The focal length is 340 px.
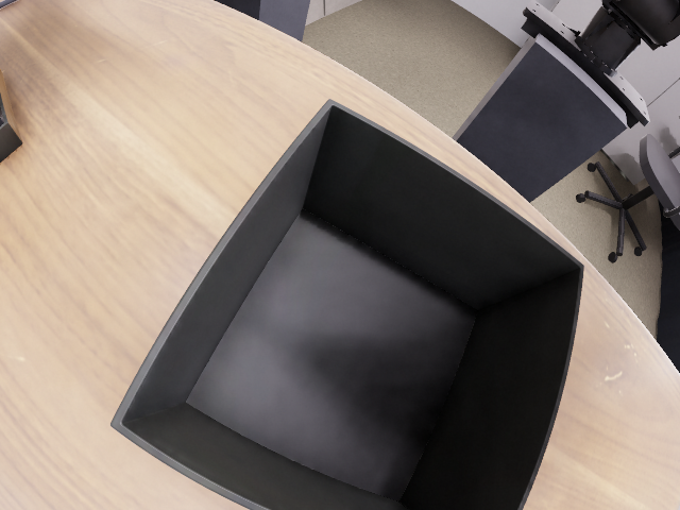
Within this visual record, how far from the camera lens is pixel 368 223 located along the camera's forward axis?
12.0cm

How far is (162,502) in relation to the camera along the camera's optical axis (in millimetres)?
85

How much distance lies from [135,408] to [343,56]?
1700 millimetres

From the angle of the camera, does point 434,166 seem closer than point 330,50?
Yes

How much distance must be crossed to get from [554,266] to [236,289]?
9.4 centimetres

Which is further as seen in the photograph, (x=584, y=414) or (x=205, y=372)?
(x=584, y=414)

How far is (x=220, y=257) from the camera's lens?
63mm

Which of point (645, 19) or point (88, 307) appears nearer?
point (88, 307)

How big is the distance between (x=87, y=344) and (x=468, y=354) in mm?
143

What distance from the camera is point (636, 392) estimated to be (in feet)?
0.479

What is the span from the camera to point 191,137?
135mm

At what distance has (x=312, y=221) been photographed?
0.132m

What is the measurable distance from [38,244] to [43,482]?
9.5 cm

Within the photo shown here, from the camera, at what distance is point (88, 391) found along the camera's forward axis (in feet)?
0.301

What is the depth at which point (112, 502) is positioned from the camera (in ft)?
0.261

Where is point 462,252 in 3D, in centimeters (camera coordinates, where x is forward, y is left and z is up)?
(10.7, -4.0, 0.1)

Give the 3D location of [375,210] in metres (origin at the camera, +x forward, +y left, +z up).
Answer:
(0.112, -0.012, 0.014)
